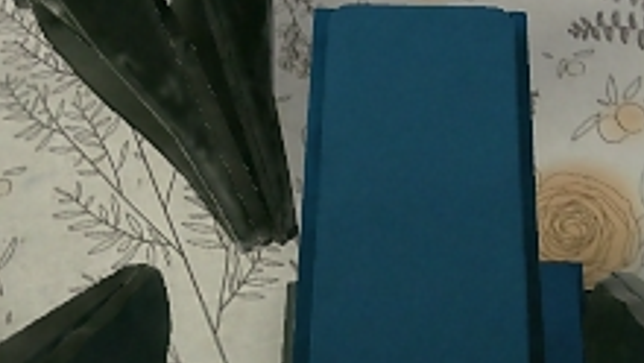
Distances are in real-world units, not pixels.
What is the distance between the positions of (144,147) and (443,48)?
201 mm

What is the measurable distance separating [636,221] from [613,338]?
7.90 inches

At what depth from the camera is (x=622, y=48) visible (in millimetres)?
349

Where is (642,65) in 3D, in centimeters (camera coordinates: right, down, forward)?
(10.3, -3.7, 34.6)

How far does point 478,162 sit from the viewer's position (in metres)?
0.144

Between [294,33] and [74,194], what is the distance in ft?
0.287

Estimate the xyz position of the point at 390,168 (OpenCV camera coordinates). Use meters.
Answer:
(0.009, -0.002, 0.144)

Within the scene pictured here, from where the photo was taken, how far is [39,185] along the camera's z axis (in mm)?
335

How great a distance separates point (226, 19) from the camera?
22.8cm

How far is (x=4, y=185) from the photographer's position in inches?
13.20

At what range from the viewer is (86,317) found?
11.9cm

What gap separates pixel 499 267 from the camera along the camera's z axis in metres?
0.137

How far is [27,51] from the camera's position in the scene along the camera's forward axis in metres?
0.358

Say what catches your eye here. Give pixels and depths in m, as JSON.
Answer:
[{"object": "blue building block", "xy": [434, 338], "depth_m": 0.133}]
